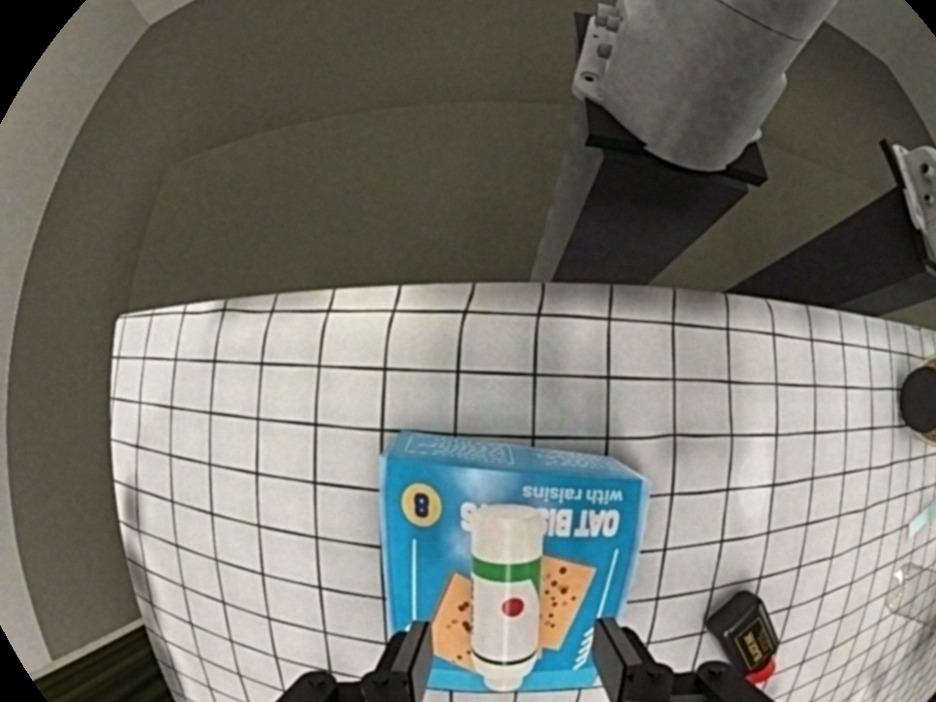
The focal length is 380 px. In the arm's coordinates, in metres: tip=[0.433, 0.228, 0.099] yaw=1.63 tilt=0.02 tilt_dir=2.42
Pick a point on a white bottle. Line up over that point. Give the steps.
White bottle: pixel (499, 609)
Where the gripper would land: (510, 616)
Offset right in the image ≈ -0.005 m
Offset up in the image ≈ 0.004 m
Image right, in the arm's axes = (cos(yaw), sin(yaw)) = (cos(1.63), sin(1.63)) = (-0.059, 0.998)
Image up, in the arm's axes = (-sin(yaw), cos(yaw)) = (-0.998, -0.059)
Move = offset right · image right + offset up · image up = -0.005 · (-0.059, 0.998) + 0.004 · (-0.998, -0.059) = (-0.004, -0.005) m
New position = tip + move = (0.433, 0.228) + (-0.004, -0.005) = (0.429, 0.223) m
Length of the move = √((-0.004)² + (-0.005)²) = 0.006 m
Already lined up (within 0.02 m)? 0.006 < 0.02, so yes
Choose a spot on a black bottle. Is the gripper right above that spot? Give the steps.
Black bottle: pixel (738, 625)
Where the gripper would land: (510, 616)
Offset right in the image ≈ 0.162 m
Offset up in the image ≈ -0.062 m
Image right, in the arm's axes = (cos(yaw), sin(yaw)) = (cos(1.63), sin(1.63)) = (-0.059, 0.998)
Image up, in the arm's axes = (-sin(yaw), cos(yaw)) = (-0.998, -0.059)
Move = offset right · image right + offset up · image up = 0.162 · (-0.059, 0.998) + (-0.062) · (-0.998, -0.059) = (0.052, 0.165) m
New position = tip + move = (0.433, 0.228) + (0.052, 0.165) = (0.485, 0.393) m
Length of the move = √(0.052² + 0.165²) = 0.173 m
Lined up (within 0.02 m)? 0.173 ≥ 0.02, so no
